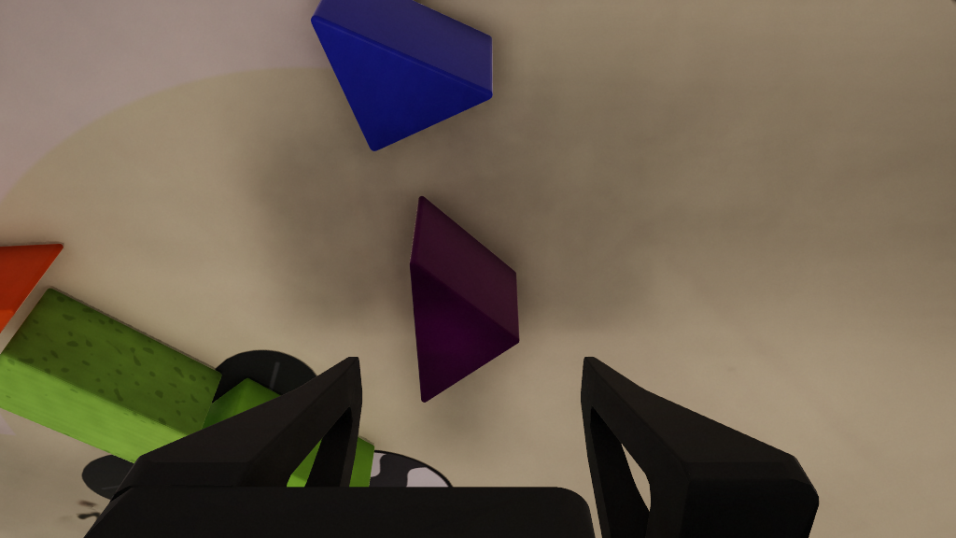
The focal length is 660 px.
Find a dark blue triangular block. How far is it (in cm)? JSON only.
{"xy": [433, 62], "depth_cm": 12.5}
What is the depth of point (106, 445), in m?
0.21
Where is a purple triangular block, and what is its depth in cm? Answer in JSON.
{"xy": [467, 316], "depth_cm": 16.9}
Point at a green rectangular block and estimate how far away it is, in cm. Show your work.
Position in the image: (71, 396)
Edge pixels: (76, 439), (132, 328)
Span in pixels = sqrt((132 - 76)^2 + (439 - 328)^2) = 124 px
Actual span: about 3.8 cm
Depth = focal length * actual span / span in pixels = 660 * 3.8 / 124 = 20.2 cm
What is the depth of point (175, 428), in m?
0.21
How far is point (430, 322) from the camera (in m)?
0.17
